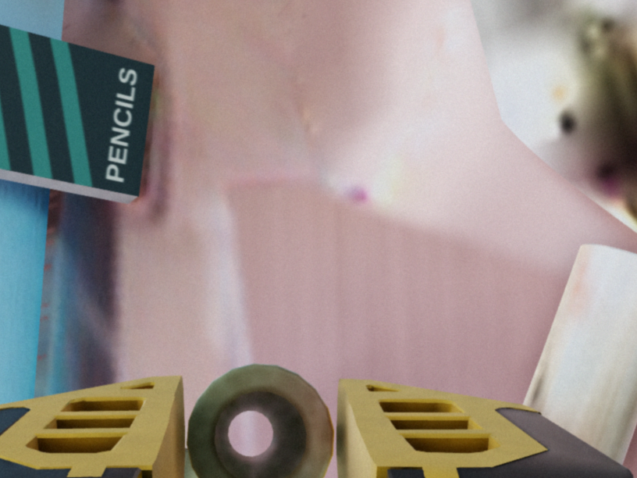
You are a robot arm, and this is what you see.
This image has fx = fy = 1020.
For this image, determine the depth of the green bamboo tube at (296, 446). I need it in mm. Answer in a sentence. The green bamboo tube at (296, 446) sits about 176 mm away.
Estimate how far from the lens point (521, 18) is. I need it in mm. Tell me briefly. 352 mm from the camera.
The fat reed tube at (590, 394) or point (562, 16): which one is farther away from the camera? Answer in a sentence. I think point (562, 16).
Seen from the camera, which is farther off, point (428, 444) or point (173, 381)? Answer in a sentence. My answer is point (173, 381).
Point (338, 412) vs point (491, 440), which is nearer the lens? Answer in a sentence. Point (491, 440) sits closer.
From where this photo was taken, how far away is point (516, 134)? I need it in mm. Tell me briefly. Depth: 341 mm.
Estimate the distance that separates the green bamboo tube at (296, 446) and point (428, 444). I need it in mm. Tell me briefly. approx 55 mm
